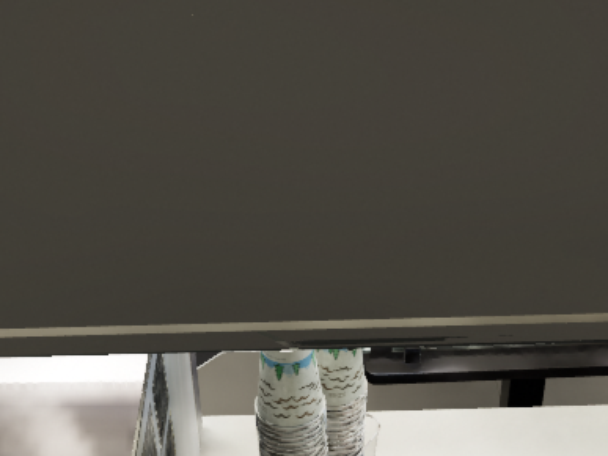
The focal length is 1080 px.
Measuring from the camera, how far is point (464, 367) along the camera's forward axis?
1.78m

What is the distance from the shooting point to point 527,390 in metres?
1.94

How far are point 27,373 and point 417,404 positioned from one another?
1.96m

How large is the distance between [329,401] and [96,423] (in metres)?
0.44

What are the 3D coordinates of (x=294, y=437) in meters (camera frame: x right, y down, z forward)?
(-0.011, 0.260, 1.337)

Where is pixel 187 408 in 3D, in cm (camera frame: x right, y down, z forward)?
(-15.8, 24.6, 148.1)

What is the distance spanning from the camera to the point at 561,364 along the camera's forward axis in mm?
1784

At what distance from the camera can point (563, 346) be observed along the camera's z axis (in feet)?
5.97

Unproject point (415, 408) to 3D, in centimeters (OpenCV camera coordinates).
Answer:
(30.4, 49.1, 293.5)

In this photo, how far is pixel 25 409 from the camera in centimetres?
106.6

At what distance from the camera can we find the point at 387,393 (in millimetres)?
2984

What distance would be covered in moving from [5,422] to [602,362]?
107.5cm

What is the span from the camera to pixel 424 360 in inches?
70.76

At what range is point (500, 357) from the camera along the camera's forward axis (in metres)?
1.80

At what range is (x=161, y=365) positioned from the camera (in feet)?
4.06

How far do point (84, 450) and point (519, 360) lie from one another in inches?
37.75
